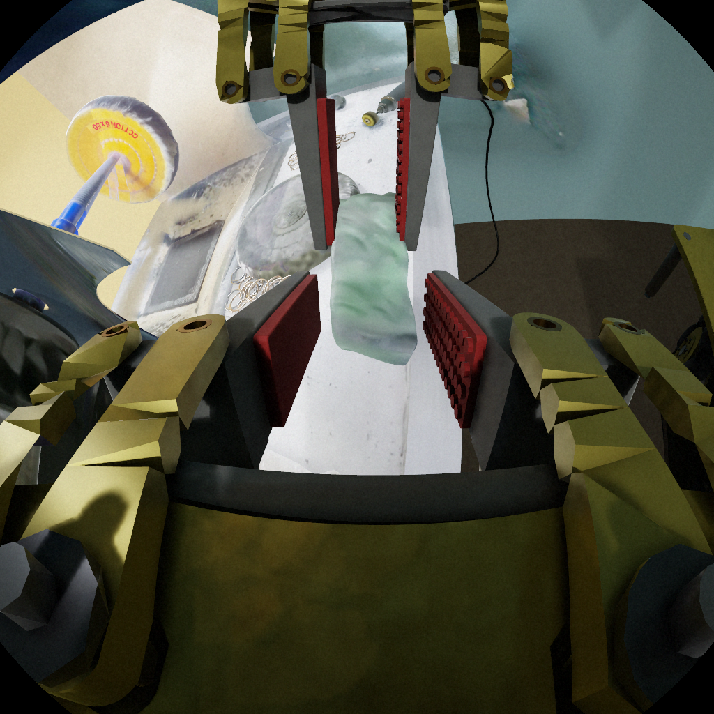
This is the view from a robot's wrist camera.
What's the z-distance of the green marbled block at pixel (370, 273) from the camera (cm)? 10.8 cm
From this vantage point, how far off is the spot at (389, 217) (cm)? 11.6 cm
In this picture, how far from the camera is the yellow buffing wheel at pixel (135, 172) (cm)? 25.1 cm
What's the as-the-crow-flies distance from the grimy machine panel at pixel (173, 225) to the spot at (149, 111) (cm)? 29.0 cm
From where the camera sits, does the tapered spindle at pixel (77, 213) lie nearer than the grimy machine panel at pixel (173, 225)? yes
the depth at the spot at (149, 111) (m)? 0.188 m
